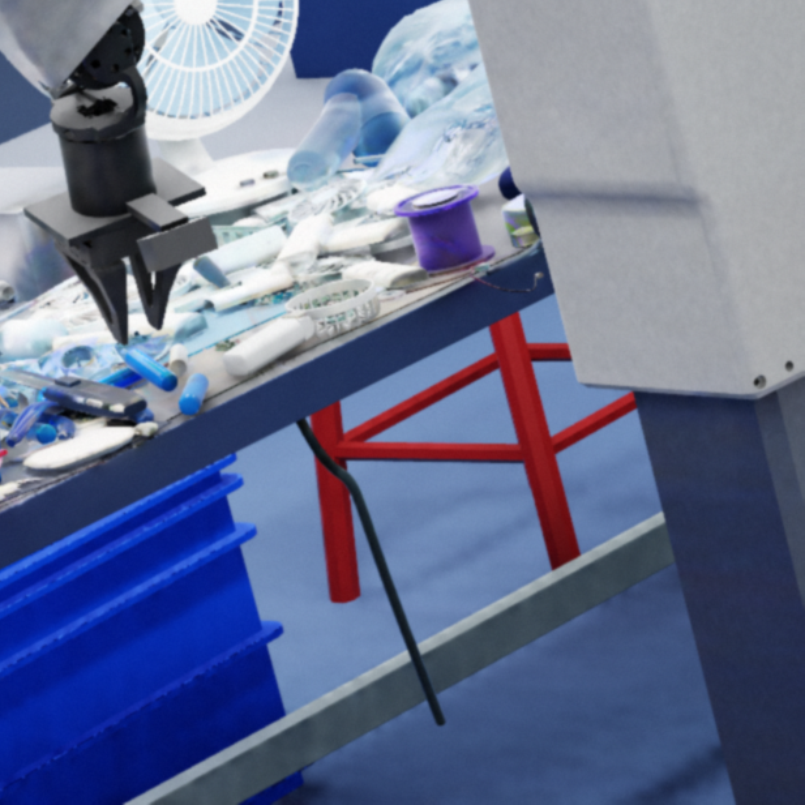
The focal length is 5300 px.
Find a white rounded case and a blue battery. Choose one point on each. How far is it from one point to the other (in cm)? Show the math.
White rounded case: pixel (45, 459), depth: about 338.0 cm
Blue battery: pixel (136, 356), depth: about 352.0 cm
Difference across the image: about 8.8 cm
Depth difference = 352.0 - 338.0 = 14.0 cm
Total distance = sqrt(difference across the image^2 + depth difference^2) = sqrt(8.8^2 + 14.0^2) = 16.5 cm
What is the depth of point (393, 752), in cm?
505.7
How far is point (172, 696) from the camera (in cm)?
488.6
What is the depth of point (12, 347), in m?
3.67
